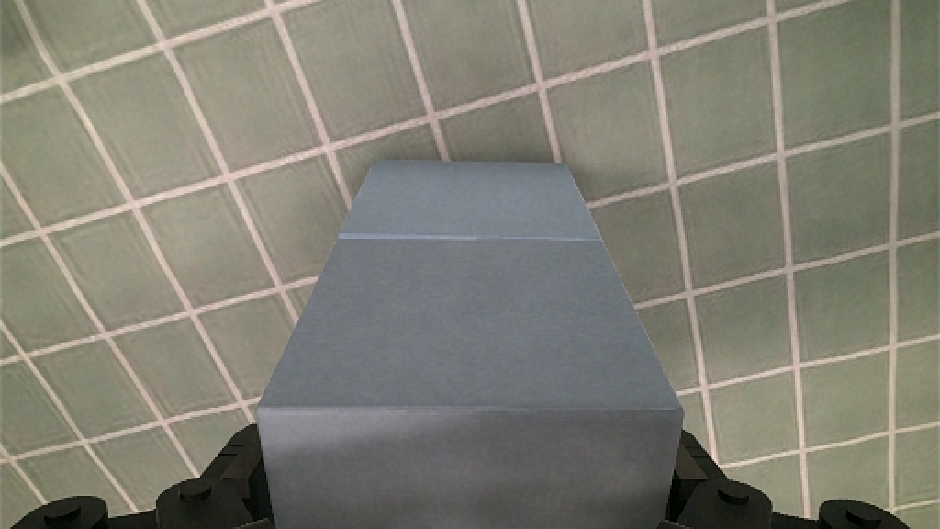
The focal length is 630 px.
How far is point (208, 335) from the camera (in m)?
0.26
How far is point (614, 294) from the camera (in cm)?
13.8
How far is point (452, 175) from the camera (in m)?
0.21
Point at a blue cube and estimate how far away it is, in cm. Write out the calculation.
Pixel: (529, 210)
Opposite edges: (354, 198), (583, 201)
Apparent size = √((583 − 354)² + (201 − 198)²) = 229 px
True size ≈ 6.9 cm
Depth = focal length × true size / apparent size = 630 × 6.9 / 229 = 19.0 cm
